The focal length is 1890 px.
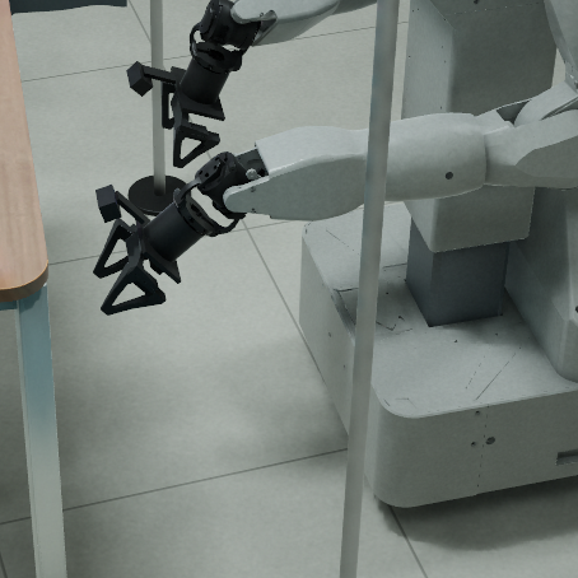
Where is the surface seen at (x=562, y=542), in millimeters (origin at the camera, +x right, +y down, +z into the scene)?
(418, 389, 2895)

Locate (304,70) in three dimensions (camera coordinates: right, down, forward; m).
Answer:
(0.033, -0.452, 3.904)

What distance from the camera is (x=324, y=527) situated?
9.533 ft

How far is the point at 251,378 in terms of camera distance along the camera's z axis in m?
3.17

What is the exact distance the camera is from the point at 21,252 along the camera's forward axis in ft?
7.29

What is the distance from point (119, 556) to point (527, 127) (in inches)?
37.82

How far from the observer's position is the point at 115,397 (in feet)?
10.23

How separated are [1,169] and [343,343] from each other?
0.76 metres

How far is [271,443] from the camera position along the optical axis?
9.992ft

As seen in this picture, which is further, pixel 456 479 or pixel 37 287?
pixel 456 479

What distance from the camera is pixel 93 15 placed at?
13.281ft

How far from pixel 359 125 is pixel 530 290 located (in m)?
0.96

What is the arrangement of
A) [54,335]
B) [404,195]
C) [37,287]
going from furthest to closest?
1. [54,335]
2. [404,195]
3. [37,287]

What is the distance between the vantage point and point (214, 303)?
331.4 cm

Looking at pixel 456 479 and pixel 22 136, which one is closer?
pixel 22 136

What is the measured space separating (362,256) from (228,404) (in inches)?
42.22

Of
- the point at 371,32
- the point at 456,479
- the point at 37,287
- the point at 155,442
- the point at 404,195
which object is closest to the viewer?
the point at 37,287

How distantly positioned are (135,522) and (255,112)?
114.2 cm

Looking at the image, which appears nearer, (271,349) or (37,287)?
(37,287)

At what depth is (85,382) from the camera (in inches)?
123.85

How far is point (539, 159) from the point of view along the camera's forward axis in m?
2.34

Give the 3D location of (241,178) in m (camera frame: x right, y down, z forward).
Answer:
(-0.058, -0.135, 2.308)
